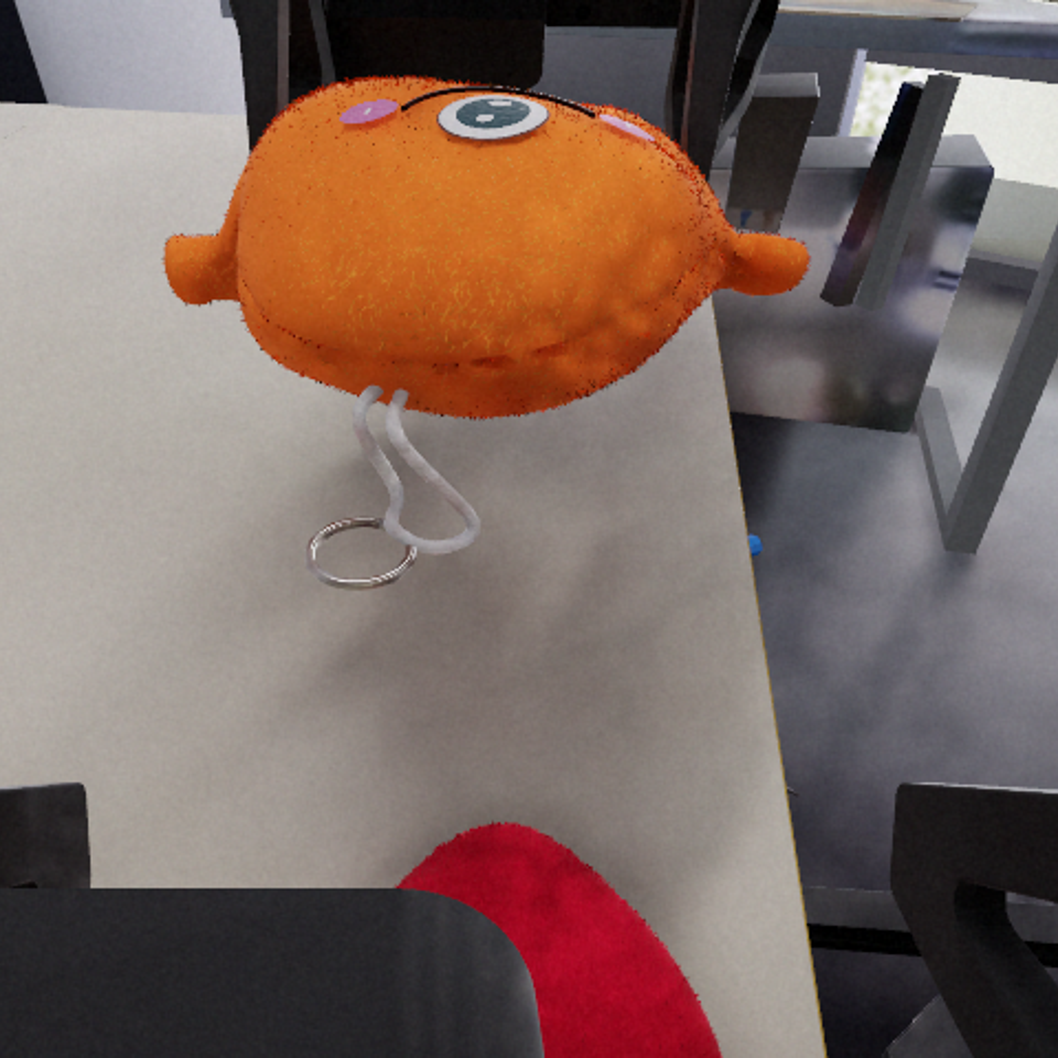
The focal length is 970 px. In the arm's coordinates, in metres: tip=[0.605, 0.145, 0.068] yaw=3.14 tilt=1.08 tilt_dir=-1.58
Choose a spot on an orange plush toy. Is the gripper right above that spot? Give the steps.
Orange plush toy: pixel (508, 314)
Where the gripper would land: (486, 922)
Gap right in the image ≈ 0.003 m
Gap up in the image ≈ 0.039 m
Image right, in the arm's axes = (cos(yaw), sin(yaw)) = (cos(3.14), sin(3.14)) = (-1.000, 0.002)
Image up, in the arm's axes = (-sin(yaw), cos(yaw)) = (-0.002, -1.000)
Move = gap right · image right + gap up · image up = 0.003 · (-1.000, 0.002) + 0.039 · (-0.002, -1.000) = (-0.003, -0.039) m
Target = tip + move = (0.605, 0.145) + (-0.003, -0.039) = (0.602, 0.106) m
Length of the move = √((-0.003)² + (-0.039)²) = 0.039 m
Lined up (within 0.02 m)? 0.039 ≥ 0.02, so no
